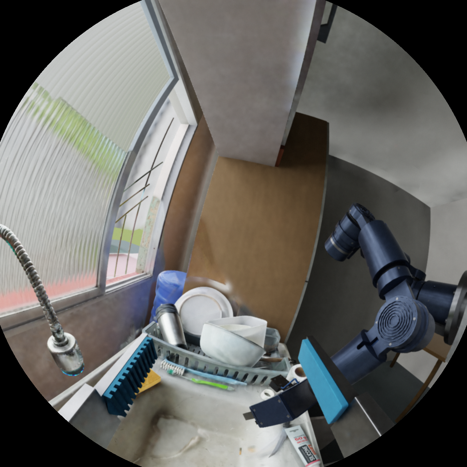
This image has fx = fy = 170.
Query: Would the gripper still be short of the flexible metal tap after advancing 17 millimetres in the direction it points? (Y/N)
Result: Y.
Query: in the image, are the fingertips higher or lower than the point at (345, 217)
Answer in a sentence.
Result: In the image, the fingertips appear lower than the point at (345, 217).
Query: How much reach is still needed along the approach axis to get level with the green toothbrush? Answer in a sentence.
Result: The approach depth from the fingertips to the green toothbrush is about 243 millimetres.
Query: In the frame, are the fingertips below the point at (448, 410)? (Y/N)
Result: N.
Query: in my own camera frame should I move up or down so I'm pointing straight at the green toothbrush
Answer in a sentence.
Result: The gripper, to aim squarely at the green toothbrush, must move in the image down.
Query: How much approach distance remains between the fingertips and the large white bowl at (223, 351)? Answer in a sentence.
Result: Ignoring sideways offset, the large white bowl is ahead of the fingertips along the gripper's axis by 281 millimetres.
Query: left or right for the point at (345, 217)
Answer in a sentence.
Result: To bring the tool in line with the point at (345, 217), nudge it right.
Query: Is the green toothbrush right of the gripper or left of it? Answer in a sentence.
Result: The green toothbrush is positioned to the gripper's left.
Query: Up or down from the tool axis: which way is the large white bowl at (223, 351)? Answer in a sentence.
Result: To aim directly at the large white bowl at (223, 351), the end effector must shift, in its own frame, down.
